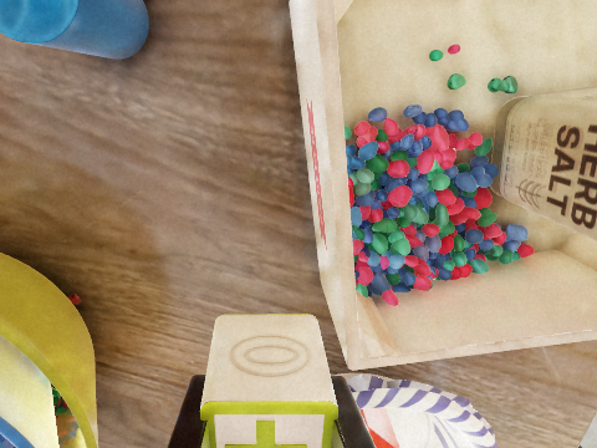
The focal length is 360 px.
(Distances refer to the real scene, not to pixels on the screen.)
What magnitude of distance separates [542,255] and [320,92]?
14.6cm

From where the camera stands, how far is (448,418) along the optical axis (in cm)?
17.8

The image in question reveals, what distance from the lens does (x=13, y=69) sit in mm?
139

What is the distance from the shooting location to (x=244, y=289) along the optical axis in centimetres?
18.8

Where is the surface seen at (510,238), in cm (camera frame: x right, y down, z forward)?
(9.6, 0.7, 17.6)

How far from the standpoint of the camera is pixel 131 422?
0.708 ft

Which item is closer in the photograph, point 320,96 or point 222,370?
point 222,370

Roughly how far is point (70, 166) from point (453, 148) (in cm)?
17.4

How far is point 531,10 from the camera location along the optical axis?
14.7 cm

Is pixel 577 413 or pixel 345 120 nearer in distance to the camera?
pixel 345 120

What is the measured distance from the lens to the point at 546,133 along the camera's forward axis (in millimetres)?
133

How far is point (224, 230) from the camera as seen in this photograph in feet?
0.574

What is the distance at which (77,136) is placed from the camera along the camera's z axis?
0.151 m

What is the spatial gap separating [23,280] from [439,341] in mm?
173

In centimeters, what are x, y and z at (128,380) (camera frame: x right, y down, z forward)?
(-10.2, 9.4, 20.4)

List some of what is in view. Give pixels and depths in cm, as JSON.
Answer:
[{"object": "wooden toy block", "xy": [261, 398], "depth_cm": 7.5}]

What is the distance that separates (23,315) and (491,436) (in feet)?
0.710

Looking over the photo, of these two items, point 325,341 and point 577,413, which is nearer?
point 325,341
